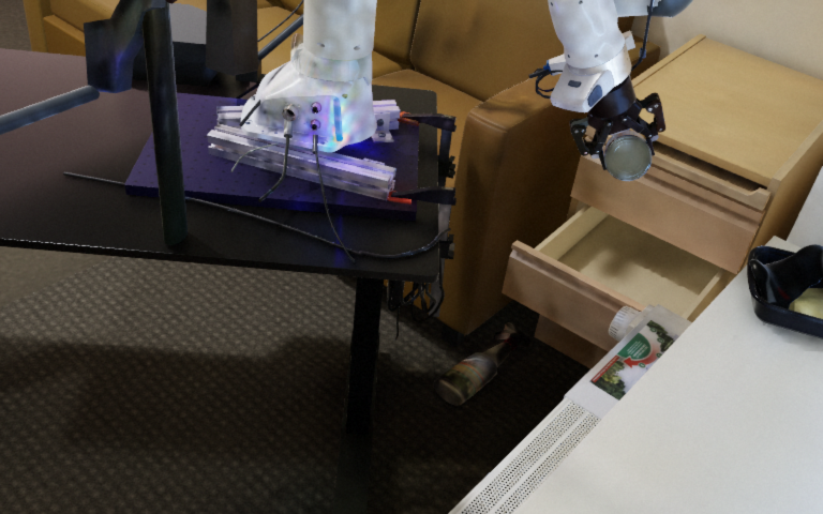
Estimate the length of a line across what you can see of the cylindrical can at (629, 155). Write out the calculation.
Actual size ≈ 7.2 cm
Edges: (604, 155), (651, 155)
Size in pixels = 651 - 604 = 47 px
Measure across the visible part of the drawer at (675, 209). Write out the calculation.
Actual size ≈ 38.3 cm
Edges: (577, 168), (751, 242)
Size in pixels = √((751 - 577)² + (242 - 168)²) = 189 px
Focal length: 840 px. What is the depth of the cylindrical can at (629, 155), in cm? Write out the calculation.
Depth = focal length × actual size / size in pixels = 840 × 7.2 / 47 = 128.7 cm
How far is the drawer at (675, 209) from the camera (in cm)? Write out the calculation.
Depth = focal length × actual size / size in pixels = 840 × 38.3 / 189 = 170.2 cm
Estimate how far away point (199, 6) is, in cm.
262.9
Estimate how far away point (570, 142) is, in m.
1.976
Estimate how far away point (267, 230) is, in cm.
127.6
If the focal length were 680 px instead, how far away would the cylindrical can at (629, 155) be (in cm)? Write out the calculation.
Depth = focal length × actual size / size in pixels = 680 × 7.2 / 47 = 104.2 cm
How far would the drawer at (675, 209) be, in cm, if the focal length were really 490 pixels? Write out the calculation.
Depth = focal length × actual size / size in pixels = 490 × 38.3 / 189 = 99.3 cm
